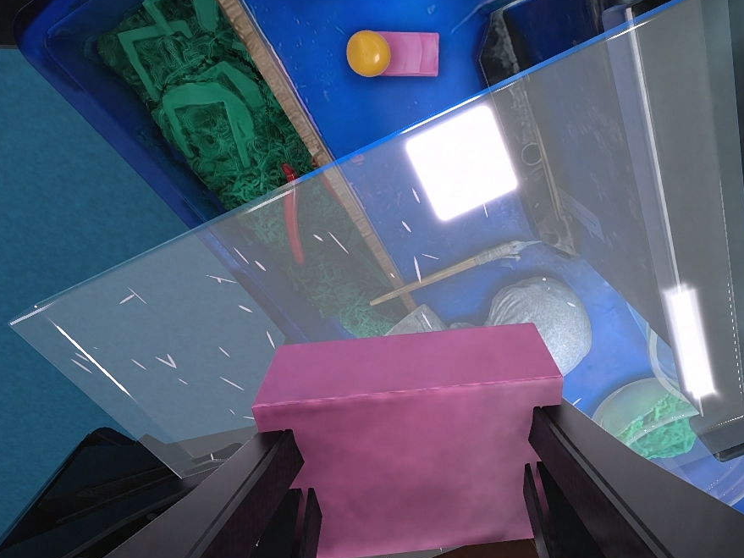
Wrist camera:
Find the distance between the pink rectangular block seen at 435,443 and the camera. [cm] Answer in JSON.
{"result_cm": 7.9}
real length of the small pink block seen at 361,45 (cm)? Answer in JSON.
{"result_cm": 4.7}
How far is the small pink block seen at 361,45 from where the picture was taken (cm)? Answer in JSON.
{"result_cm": 19.2}
